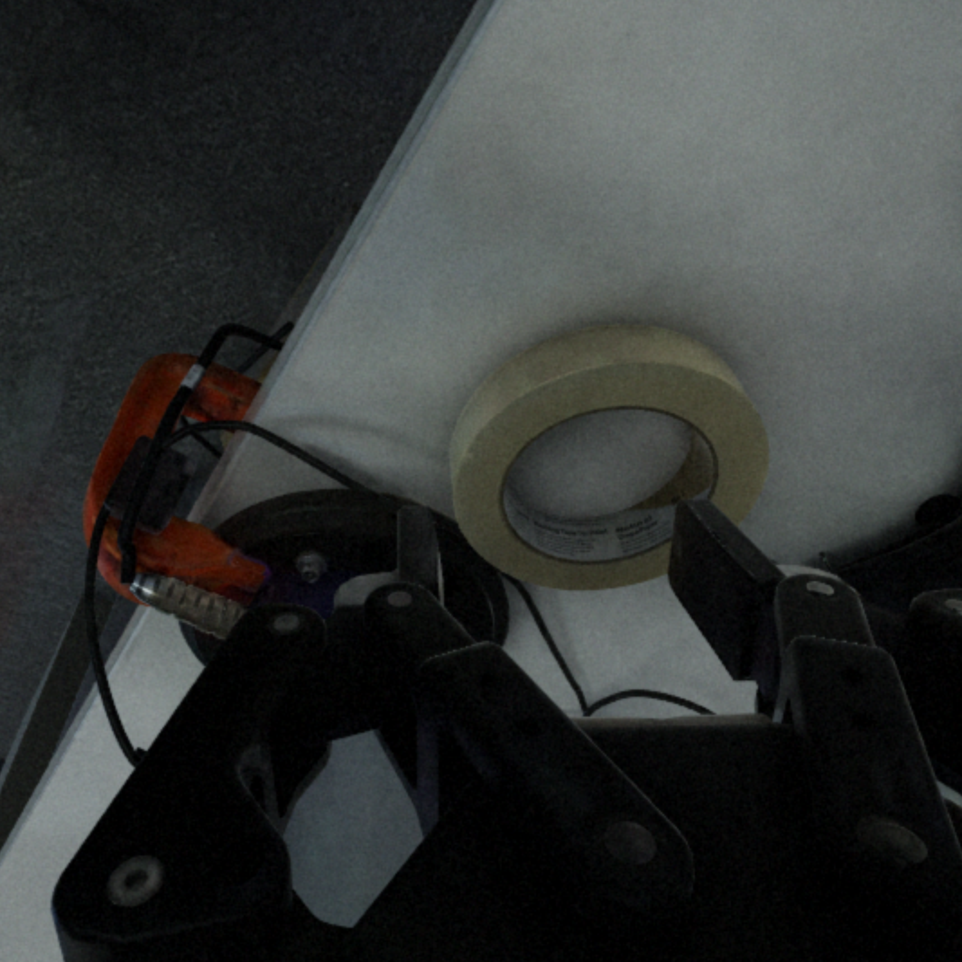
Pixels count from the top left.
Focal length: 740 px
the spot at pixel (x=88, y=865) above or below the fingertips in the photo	below
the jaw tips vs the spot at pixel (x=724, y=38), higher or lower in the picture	lower
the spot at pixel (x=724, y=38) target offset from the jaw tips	2 inches right, 4 inches up and 3 inches forward
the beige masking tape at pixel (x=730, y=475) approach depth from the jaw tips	4 inches
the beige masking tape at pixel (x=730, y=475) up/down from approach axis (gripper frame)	1 inch down
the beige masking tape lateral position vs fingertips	4 inches right
